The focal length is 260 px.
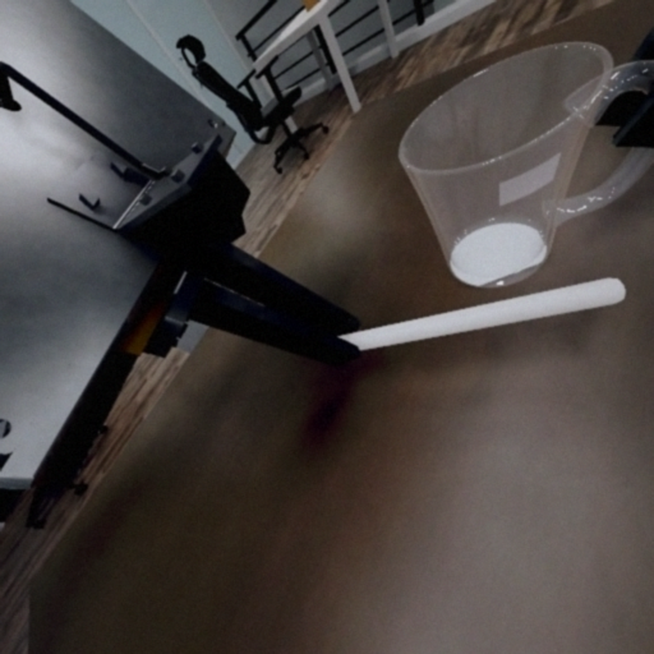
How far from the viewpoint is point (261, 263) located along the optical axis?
0.419ft

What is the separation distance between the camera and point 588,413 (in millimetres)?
129

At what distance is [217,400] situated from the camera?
27.7cm

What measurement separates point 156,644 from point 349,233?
15.12 inches

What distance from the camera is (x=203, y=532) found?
0.206 m

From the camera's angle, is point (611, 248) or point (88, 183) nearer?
point (88, 183)

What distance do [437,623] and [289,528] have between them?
0.308ft

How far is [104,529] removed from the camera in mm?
266

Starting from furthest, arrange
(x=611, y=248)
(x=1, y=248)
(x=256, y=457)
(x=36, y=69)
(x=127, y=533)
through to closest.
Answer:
(x=127, y=533), (x=256, y=457), (x=611, y=248), (x=36, y=69), (x=1, y=248)

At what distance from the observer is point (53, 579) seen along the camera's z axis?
26.8 centimetres

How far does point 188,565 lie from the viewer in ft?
0.650

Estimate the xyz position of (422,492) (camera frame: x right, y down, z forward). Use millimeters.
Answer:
(54, 94, 147)

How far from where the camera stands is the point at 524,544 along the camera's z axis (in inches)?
4.65

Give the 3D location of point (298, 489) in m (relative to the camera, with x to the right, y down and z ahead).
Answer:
(-0.020, 0.116, 0.184)

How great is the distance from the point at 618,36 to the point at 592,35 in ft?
0.102

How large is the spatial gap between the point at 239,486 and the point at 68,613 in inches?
8.29

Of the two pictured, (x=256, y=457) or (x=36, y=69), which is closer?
(x=36, y=69)

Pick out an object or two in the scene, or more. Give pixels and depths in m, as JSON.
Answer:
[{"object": "clear cup", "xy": [510, 114], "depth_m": 0.148}, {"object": "white straw", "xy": [488, 312], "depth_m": 0.121}]
